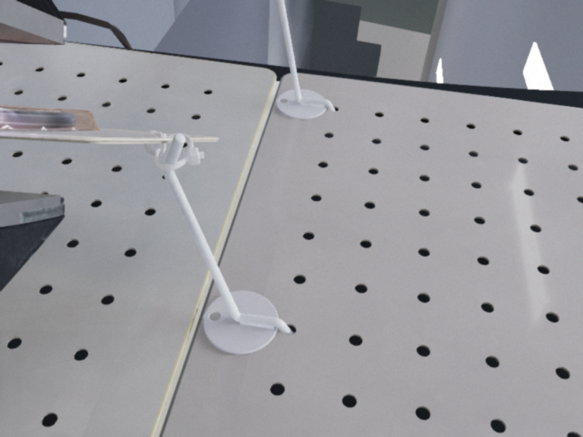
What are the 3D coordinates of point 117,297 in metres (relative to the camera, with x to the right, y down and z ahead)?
(-0.078, 0.036, 0.267)

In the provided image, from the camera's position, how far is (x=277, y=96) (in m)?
0.391

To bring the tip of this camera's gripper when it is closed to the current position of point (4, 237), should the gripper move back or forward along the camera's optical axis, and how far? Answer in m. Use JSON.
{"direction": "back", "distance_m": 0.024}

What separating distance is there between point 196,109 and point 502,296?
0.701 ft

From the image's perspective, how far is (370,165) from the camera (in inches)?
13.50

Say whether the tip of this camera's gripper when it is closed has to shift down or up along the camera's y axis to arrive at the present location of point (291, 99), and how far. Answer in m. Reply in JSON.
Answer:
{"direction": "up", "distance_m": 0.051}

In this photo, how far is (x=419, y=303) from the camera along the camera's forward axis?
0.272m

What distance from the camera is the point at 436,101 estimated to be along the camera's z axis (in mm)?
395

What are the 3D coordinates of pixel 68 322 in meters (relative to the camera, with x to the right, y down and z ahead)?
(-0.096, 0.045, 0.256)

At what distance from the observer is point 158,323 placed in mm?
258

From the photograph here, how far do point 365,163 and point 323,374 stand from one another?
0.465 feet

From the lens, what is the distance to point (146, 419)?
227 mm

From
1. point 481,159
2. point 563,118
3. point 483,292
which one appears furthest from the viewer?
point 563,118

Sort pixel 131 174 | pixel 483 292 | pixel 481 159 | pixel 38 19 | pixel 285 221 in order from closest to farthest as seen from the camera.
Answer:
pixel 38 19, pixel 483 292, pixel 285 221, pixel 131 174, pixel 481 159

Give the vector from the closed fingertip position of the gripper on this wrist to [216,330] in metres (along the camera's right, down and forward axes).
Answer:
(0.042, 0.075, 0.095)

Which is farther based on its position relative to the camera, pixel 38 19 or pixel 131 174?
pixel 131 174

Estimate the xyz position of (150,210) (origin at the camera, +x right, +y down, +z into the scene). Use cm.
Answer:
(-9.7, -0.5, 40.8)

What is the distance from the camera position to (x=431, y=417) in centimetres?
23.2

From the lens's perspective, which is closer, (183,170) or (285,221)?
(285,221)

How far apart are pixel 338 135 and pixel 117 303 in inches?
6.68

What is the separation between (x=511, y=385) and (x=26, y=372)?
196mm

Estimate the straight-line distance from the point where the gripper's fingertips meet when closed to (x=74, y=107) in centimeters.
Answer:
22.2

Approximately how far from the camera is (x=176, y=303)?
0.874 feet

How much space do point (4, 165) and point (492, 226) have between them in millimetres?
266

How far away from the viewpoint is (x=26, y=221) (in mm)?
144

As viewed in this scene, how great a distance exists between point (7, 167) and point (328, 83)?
20.8cm

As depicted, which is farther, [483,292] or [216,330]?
[483,292]
